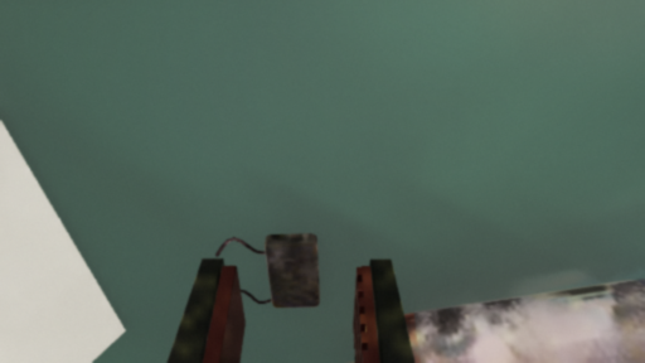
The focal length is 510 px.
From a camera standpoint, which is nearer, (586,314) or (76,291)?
(586,314)

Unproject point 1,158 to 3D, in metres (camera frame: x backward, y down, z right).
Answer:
(-0.138, -0.006, -0.088)

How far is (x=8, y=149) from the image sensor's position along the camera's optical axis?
0.137 meters

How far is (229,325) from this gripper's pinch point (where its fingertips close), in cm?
1.8

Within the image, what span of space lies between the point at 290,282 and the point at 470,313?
58 millimetres

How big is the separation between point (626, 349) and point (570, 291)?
0.023m

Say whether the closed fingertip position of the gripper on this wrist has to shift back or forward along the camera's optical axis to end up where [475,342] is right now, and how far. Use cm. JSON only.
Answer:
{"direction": "forward", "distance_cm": 3.6}

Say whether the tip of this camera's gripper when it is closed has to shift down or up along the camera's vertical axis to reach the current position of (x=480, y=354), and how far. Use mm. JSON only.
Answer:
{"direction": "down", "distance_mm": 23}

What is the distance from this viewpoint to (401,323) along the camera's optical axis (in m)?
0.097

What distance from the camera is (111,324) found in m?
0.179

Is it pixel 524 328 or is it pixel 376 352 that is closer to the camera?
pixel 376 352

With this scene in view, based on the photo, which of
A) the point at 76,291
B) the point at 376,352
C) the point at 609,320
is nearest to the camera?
the point at 376,352

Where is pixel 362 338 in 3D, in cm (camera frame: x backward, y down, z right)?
(-9.6, 3.0, 0.7)

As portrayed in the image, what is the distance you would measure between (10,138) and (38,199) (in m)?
0.021

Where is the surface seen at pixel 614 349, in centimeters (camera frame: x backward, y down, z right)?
(-14.1, 4.7, 8.1)

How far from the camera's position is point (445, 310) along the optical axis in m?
0.166

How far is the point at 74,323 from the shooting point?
0.587 feet

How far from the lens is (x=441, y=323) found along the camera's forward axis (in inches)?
6.27

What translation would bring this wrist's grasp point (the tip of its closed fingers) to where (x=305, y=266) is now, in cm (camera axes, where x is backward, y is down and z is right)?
(-4.5, -0.1, 0.0)

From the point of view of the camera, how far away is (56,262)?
0.162 m

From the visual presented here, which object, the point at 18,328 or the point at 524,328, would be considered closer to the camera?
the point at 524,328

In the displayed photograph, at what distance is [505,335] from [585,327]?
0.072ft

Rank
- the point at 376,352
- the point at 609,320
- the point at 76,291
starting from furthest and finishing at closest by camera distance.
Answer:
the point at 76,291
the point at 609,320
the point at 376,352

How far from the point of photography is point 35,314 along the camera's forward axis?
176 millimetres

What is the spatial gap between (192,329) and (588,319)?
115 mm

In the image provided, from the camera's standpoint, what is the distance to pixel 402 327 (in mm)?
96
